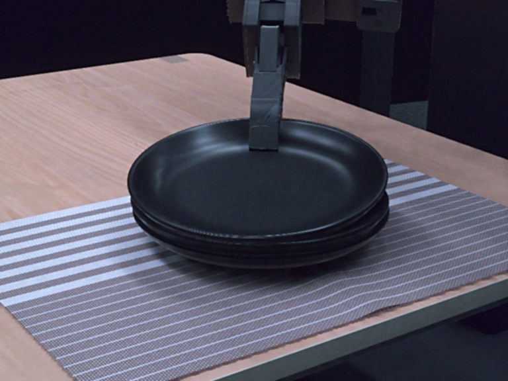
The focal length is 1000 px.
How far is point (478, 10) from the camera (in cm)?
121.7
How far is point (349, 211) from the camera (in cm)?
77.0
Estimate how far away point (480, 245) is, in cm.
82.2
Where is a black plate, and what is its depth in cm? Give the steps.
Pixel: (219, 181)
Edge pixels: (127, 180), (388, 180)
Span in the image = 388 - 127 = 261 px
Actual span: about 20.9 cm
Distance from the camera = focal length * actual span / span in the image = 1000 * 20.9 / 261 = 80.1 cm
